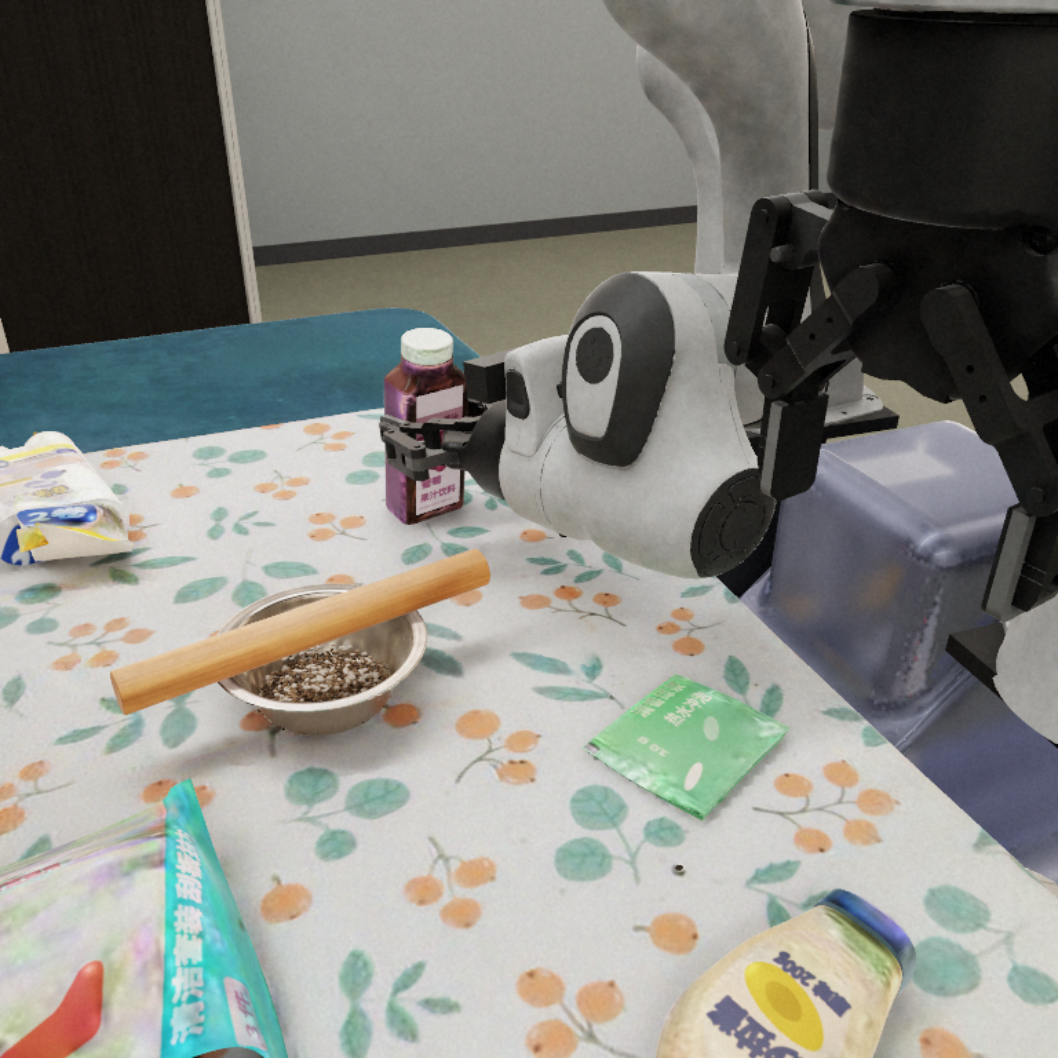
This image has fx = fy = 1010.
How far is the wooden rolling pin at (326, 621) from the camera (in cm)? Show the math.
Actual size ≈ 24.1 cm
Endpoints: (115, 694), (488, 566)
Size in the image = √((488 − 115)² + (694 − 566)²) = 394 px
Depth = focal length × actual size / size in the image = 1010 × 24.1 / 394 = 61.8 cm
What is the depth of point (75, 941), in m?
0.434
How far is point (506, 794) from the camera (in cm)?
58.1
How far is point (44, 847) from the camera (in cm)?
54.4
